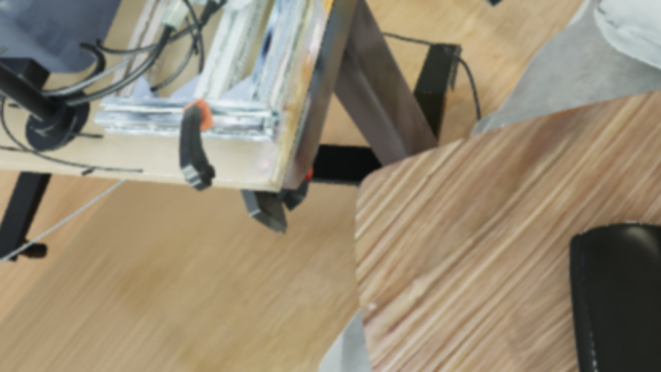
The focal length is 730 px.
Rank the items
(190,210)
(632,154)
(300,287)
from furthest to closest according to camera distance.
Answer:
(190,210), (300,287), (632,154)

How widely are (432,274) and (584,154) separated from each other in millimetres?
129

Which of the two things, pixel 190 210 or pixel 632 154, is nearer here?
pixel 632 154

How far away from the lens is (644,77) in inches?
38.34

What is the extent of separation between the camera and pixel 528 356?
0.44m

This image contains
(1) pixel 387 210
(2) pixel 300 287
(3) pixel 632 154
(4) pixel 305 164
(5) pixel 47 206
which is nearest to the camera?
(3) pixel 632 154

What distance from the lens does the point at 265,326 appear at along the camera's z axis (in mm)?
1643

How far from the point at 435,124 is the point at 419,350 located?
3.549 ft

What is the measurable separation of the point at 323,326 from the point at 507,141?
1.15 metres

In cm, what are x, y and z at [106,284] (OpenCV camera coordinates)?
(-55.4, 24.4, 186.2)

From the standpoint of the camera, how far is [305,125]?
932 millimetres

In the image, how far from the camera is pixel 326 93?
3.218 ft

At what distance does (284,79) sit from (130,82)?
7.90 inches

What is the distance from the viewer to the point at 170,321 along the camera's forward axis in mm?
1744

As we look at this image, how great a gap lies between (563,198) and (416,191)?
10.0 cm

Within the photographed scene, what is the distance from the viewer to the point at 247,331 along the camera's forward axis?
165.5cm

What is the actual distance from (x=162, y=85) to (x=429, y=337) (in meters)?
0.60

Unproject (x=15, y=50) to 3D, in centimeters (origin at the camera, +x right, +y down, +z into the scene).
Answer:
(-44.0, -19.1, 103.9)

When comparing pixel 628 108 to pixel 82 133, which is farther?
pixel 82 133

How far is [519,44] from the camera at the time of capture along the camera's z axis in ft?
5.59

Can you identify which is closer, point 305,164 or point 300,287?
point 305,164

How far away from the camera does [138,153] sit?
0.96 m

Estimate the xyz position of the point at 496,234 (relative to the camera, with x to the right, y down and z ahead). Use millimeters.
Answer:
(109, 32, 473)
